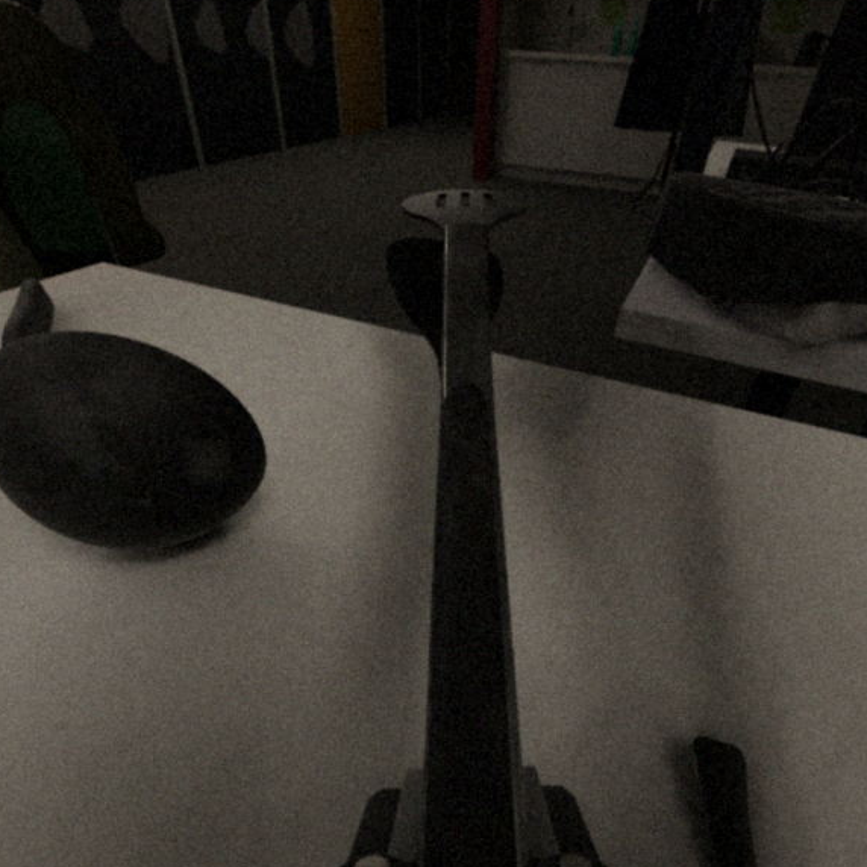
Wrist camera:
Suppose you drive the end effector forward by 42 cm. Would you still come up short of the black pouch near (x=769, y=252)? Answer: nope
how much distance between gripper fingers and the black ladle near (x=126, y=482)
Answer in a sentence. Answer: The black ladle near (x=126, y=482) sits 13.7 cm from the gripper's fingertips.
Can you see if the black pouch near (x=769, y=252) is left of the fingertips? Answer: nope
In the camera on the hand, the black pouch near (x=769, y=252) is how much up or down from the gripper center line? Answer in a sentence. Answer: In tool coordinates, the vertical delta from the gripper's pointing axis to the black pouch near (x=769, y=252) is 24.5 cm up.
